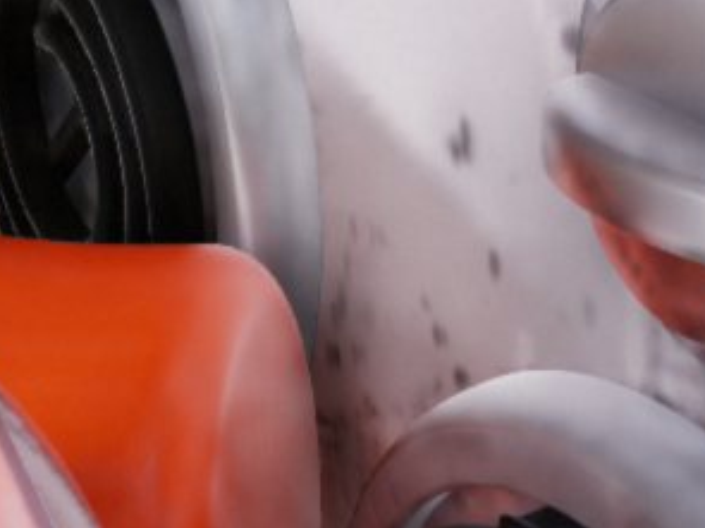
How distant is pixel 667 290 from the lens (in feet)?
0.611

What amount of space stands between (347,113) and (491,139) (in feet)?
0.123

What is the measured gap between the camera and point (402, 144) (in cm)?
25.2

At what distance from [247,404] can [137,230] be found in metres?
0.066

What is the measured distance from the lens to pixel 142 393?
0.732ft

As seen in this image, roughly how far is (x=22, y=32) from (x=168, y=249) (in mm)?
107

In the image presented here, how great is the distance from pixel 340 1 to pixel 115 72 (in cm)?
5.1

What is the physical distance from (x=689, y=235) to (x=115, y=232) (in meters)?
0.161

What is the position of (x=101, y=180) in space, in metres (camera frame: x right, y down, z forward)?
(-0.042, -0.014, 0.307)

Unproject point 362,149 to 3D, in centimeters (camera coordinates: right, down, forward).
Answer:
(0.1, -1.6, 26.2)

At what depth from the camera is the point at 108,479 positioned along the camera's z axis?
0.718ft

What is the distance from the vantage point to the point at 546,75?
0.217 m

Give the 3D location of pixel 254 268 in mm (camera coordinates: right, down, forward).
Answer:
(-13, 1, 254)

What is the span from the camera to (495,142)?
0.756ft

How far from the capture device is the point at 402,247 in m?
0.258

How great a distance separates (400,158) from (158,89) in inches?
1.97

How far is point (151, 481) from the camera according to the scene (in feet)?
0.717

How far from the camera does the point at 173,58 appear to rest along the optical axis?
0.289 metres
